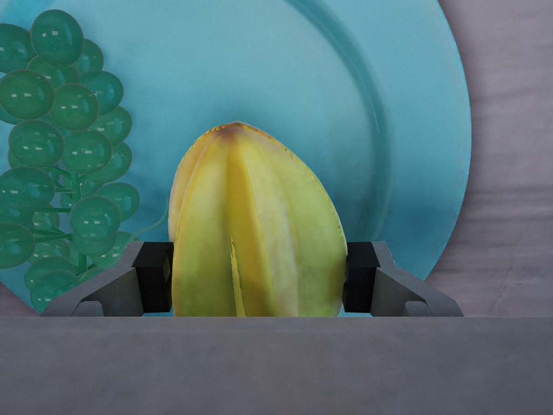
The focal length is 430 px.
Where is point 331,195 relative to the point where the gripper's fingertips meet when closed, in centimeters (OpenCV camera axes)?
(3.2, -2.2, 4.8)

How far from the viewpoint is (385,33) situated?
15.7cm

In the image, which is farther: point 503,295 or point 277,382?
point 503,295

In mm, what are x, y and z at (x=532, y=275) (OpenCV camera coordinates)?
(128, 34, 215)

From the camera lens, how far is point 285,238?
0.115 metres

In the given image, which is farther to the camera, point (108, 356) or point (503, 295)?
point (503, 295)

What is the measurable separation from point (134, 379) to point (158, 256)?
56mm

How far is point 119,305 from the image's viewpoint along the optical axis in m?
0.126

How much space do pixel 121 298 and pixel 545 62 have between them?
0.584ft

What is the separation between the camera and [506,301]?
0.736ft

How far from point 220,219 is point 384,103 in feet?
0.305

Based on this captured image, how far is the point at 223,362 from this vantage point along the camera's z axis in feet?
0.278

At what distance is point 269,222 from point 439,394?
0.053 metres

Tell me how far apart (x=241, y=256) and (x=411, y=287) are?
48 mm

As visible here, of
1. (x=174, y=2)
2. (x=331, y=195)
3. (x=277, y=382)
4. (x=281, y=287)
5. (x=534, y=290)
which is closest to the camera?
(x=277, y=382)

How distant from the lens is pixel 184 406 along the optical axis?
76 millimetres

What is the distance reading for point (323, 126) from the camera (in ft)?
0.600

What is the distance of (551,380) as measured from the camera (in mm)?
81

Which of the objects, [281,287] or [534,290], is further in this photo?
[534,290]

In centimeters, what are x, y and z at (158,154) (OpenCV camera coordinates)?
(-5.3, -2.4, 19.5)

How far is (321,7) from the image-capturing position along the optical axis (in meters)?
0.157

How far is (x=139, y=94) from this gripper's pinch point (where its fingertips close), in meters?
0.089

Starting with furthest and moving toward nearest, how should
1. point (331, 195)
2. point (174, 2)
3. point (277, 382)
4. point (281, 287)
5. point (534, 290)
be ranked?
point (534, 290) → point (331, 195) → point (174, 2) → point (281, 287) → point (277, 382)

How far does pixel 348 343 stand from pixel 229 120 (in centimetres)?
12.1

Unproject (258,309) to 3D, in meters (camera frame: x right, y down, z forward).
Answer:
(-0.005, 0.027, 0.113)

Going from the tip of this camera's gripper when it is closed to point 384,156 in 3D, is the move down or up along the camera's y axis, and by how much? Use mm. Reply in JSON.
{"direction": "up", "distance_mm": 38}

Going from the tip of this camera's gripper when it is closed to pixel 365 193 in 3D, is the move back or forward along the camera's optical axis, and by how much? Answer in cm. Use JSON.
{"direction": "forward", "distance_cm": 4.6}
